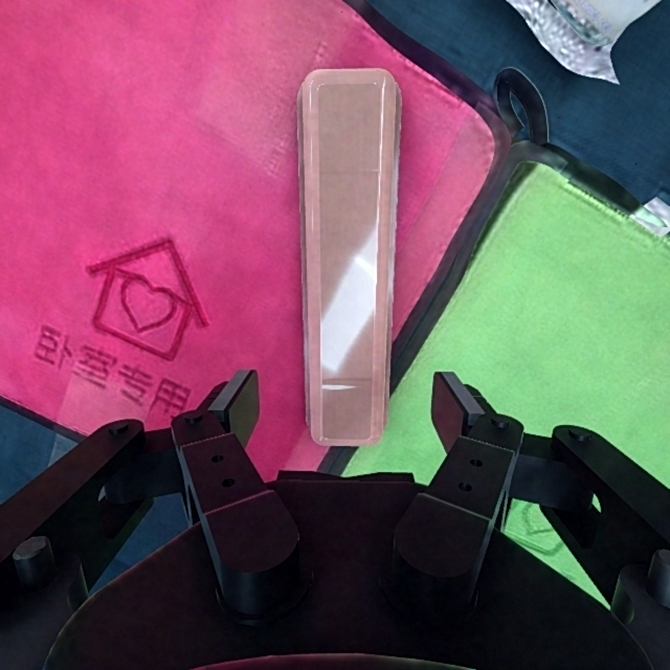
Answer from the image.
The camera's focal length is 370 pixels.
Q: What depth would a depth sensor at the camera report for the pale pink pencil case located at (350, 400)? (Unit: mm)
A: 210
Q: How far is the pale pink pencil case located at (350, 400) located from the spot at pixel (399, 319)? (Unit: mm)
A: 56
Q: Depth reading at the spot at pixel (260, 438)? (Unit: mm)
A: 251
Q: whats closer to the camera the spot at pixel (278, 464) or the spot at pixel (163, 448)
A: spot at pixel (163, 448)
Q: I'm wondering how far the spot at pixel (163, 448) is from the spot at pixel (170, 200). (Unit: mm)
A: 157
